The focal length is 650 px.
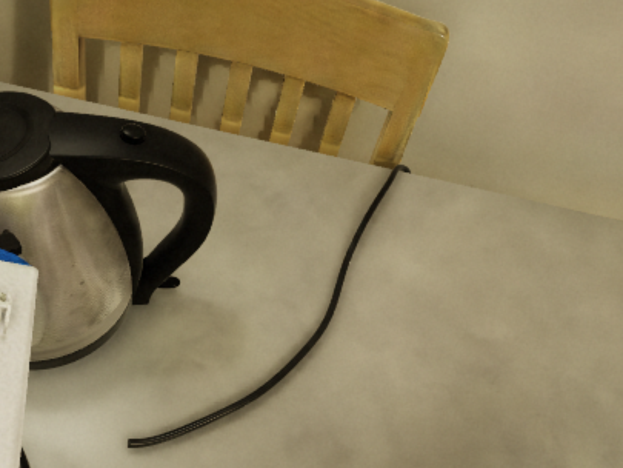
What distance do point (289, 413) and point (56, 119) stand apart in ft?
0.981

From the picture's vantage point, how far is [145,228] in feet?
2.035

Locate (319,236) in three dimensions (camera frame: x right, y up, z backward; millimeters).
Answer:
(6, -2, -660)

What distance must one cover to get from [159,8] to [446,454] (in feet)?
1.729

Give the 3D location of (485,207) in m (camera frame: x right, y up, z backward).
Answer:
(0.191, 0.030, -0.735)

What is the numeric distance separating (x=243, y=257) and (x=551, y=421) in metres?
0.318

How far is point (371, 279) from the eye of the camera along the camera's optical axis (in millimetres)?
643

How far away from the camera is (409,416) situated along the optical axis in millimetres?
565

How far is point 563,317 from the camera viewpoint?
0.666 m

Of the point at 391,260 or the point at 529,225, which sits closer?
the point at 391,260

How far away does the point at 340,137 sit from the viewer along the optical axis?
771 millimetres

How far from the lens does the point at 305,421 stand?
541mm

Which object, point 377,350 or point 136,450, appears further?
point 377,350

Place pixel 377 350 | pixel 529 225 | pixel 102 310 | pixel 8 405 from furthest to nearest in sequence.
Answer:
pixel 529 225 > pixel 377 350 > pixel 102 310 > pixel 8 405

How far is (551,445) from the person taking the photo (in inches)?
22.77

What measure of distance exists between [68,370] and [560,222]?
0.543m

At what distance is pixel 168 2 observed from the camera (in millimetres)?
684
